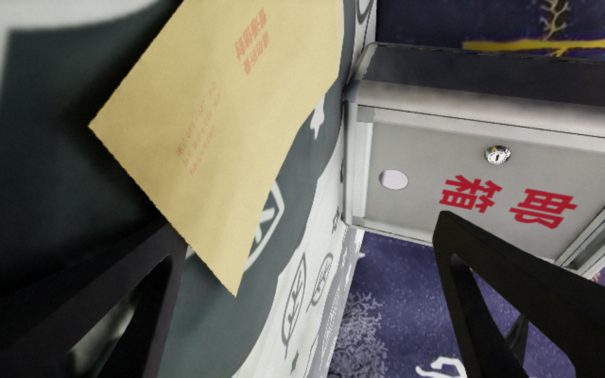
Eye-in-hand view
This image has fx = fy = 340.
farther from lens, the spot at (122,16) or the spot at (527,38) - the spot at (527,38)
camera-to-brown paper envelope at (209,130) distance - 12 centimeters
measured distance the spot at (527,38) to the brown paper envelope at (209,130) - 38 centimeters
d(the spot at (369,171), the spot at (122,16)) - 31 centimeters
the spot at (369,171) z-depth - 37 centimeters
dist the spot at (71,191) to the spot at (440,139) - 29 centimeters
